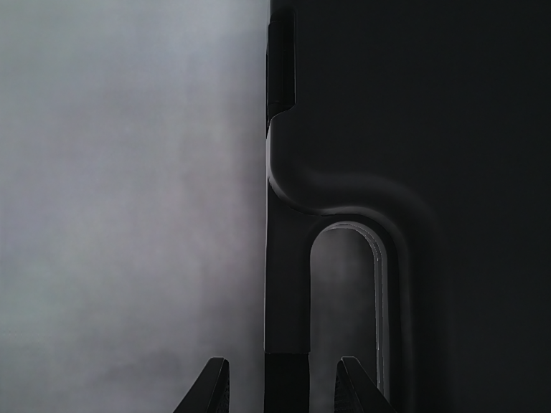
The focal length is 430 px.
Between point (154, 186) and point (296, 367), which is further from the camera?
point (154, 186)

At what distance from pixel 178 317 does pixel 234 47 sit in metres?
0.114

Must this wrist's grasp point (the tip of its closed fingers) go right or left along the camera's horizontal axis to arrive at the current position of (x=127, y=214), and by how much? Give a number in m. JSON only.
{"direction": "left", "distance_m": 0.062}

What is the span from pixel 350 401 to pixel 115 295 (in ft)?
0.326

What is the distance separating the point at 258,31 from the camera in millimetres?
182

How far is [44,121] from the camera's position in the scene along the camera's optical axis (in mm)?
177

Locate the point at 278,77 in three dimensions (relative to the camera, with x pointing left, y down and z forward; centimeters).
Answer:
(-0.1, -3.7, 12.3)

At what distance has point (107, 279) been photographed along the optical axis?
166mm

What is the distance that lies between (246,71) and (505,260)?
123 mm

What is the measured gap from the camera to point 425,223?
111 mm

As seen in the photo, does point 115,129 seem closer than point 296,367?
No

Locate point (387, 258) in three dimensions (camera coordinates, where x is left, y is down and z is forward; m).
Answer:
(-0.034, 0.016, 0.130)

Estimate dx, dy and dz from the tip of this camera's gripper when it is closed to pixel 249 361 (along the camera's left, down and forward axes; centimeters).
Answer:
(1.2, 0.4, 2.9)

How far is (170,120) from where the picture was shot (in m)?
0.176

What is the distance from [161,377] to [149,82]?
0.388 feet

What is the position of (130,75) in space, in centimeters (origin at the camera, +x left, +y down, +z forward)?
(6.1, -5.5, 18.0)

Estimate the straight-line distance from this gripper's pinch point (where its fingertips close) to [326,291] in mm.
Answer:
43

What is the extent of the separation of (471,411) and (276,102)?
94 millimetres

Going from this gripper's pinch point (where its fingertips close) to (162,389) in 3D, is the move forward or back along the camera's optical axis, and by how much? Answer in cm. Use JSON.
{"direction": "forward", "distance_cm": 2.8}

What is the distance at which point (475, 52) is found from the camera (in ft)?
0.384

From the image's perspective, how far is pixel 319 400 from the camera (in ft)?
0.518

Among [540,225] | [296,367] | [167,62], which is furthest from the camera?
[167,62]

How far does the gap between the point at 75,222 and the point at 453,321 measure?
0.463 ft

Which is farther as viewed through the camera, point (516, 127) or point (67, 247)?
point (67, 247)

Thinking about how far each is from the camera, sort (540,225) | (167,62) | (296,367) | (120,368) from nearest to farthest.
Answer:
(540,225), (296,367), (120,368), (167,62)

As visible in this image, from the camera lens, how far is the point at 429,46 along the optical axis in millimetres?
117

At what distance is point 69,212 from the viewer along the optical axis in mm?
170
